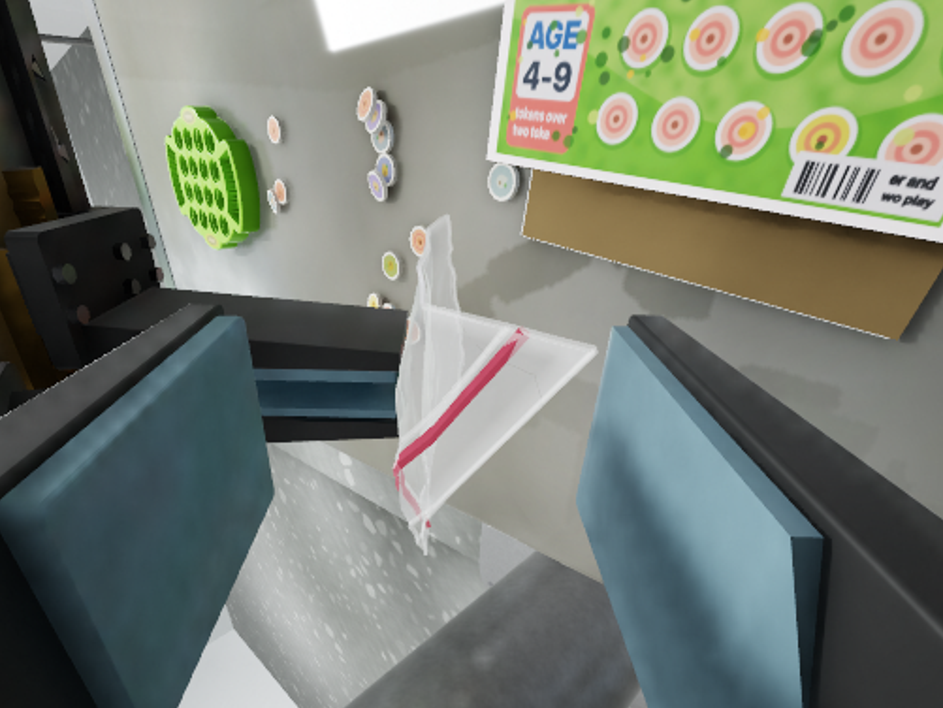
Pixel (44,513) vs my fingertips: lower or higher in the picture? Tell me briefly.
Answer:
In the picture, pixel (44,513) appears lower than the fingertips.
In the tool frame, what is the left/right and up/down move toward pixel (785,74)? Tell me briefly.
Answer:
Move 9.3 centimeters to the right and 4.7 centimeters up.
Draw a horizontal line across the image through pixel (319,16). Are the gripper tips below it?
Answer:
Yes.
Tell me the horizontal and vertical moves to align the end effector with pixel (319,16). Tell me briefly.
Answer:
Roughly 7.1 centimeters to the left and 9.0 centimeters up.
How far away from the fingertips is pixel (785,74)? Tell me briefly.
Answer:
About 14.7 centimeters straight-line.
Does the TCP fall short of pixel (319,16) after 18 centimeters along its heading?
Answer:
Yes
